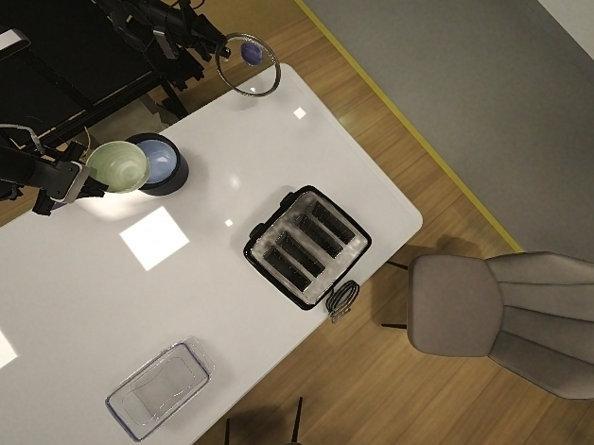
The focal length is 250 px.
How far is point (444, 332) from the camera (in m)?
1.055
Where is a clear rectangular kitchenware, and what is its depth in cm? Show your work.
Position in the image: (169, 382)
Opposite edges: (142, 365), (178, 410)
Apparent size = √((178 - 142)² + (410 - 365)²) = 58 px
Actual size ≈ 13.7 cm
Distance = focal length · actual size / apparent size = 250 · 13.7 / 58 = 59.1 cm
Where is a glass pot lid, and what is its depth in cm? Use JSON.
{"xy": [243, 52], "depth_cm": 61.1}
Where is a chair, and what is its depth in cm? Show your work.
Position in the image: (584, 313)
Opposite edges: (513, 372), (543, 251)
Apparent size = √((543 - 513)² + (372 - 251)²) = 125 px
Actual size ≈ 47.5 cm
Distance = focal length · actual size / apparent size = 250 · 47.5 / 125 = 95.0 cm
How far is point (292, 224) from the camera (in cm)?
61.6
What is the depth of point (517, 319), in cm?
105.7
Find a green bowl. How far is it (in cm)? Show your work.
Position in the image: (119, 165)
Opposite edges: (101, 145), (137, 189)
Apparent size = √((137 - 101)² + (189 - 145)²) = 57 px
Actual size ≈ 13.5 cm
Distance = focal length · actual size / apparent size = 250 · 13.5 / 57 = 59.2 cm
